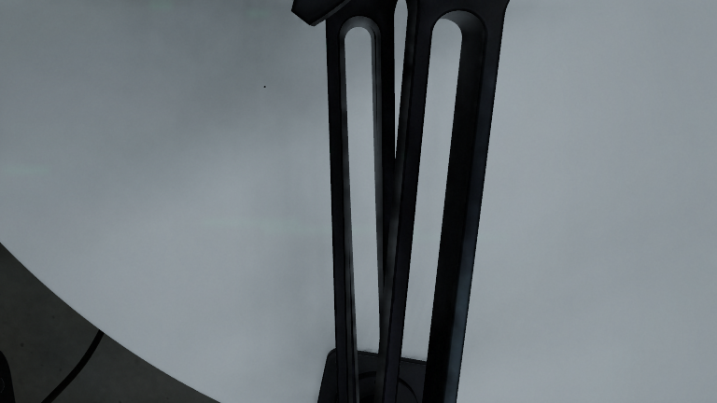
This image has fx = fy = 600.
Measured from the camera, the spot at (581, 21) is 0.352 m away.
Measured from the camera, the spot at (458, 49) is 0.356 m away.
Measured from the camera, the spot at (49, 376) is 1.189 m away.
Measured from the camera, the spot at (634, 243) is 0.384 m away.
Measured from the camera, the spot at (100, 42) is 0.356 m away.
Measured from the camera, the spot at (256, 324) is 0.399 m away.
